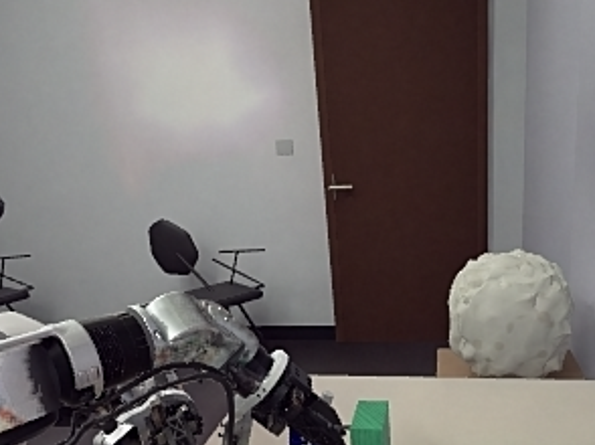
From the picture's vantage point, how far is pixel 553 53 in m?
2.10

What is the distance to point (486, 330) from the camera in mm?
1443

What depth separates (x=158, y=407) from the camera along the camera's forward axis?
634 mm

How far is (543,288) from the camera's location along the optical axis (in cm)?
140.3

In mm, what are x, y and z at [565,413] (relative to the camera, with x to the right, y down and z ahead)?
(458, 328, 863)

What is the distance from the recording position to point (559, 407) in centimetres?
88.4

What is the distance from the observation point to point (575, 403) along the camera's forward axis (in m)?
0.89

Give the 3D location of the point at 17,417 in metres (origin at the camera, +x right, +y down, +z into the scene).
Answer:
(-0.190, 0.137, 0.379)

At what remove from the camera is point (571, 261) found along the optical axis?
1748 millimetres

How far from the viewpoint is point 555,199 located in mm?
2035

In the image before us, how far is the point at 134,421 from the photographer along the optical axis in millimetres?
664
